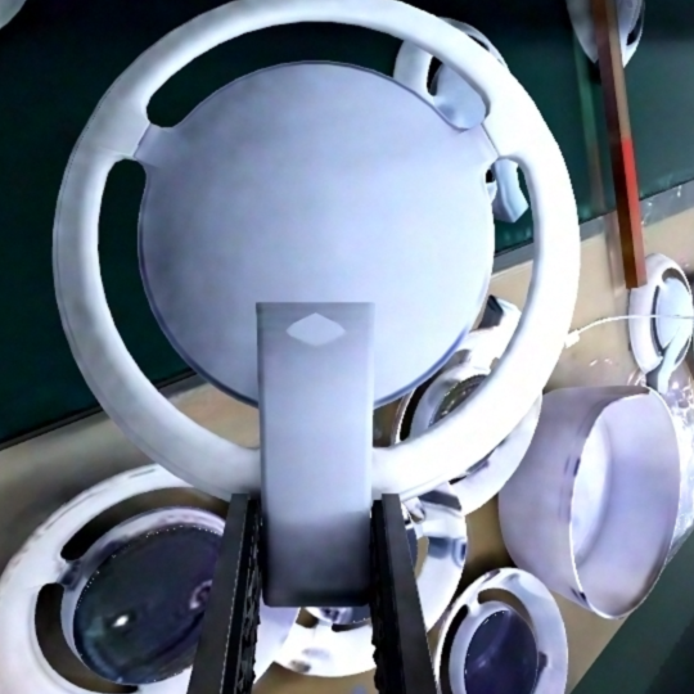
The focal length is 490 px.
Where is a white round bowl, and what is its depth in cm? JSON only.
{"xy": [586, 530], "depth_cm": 45.6}
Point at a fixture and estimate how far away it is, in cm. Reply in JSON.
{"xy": [154, 620], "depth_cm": 21.0}
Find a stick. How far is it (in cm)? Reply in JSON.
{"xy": [614, 112], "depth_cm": 43.6}
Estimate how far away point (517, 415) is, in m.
0.12
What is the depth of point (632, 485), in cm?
45.6
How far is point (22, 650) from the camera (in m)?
0.19
